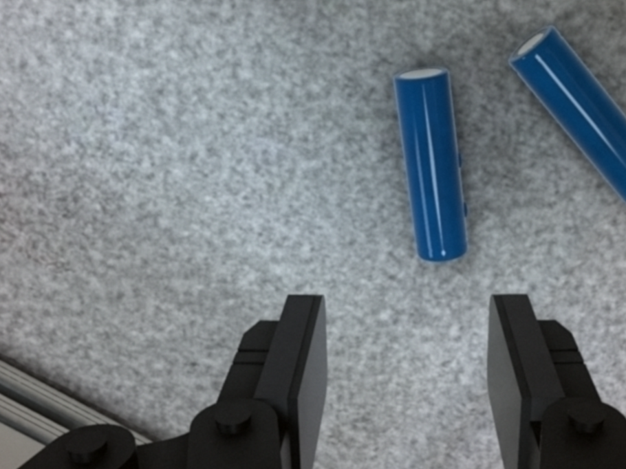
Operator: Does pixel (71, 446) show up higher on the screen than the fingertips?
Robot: No.
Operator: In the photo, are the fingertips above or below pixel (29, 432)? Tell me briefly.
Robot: The fingertips appear above pixel (29, 432) in the photo.
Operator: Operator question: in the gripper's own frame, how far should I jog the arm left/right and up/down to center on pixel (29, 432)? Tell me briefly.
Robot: The gripper should go 0.135 meters left and 0.101 meters down.
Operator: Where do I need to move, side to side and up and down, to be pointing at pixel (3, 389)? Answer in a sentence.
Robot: The sideways and vertical offset from the gripper's axis to pixel (3, 389) is 0.152 meters left and 0.095 meters down.
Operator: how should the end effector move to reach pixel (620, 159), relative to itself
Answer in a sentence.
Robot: Reaching pixel (620, 159) means the fingers travel 0.070 meters right, 0.002 meters up and 0.116 meters forward.
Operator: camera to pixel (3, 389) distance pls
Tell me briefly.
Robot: The camera is separated from pixel (3, 389) by 0.308 meters.
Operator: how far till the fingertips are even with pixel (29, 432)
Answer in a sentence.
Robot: Pixel (29, 432) lies ahead of the gripper tips, along the gripper axis, by 0.114 meters.
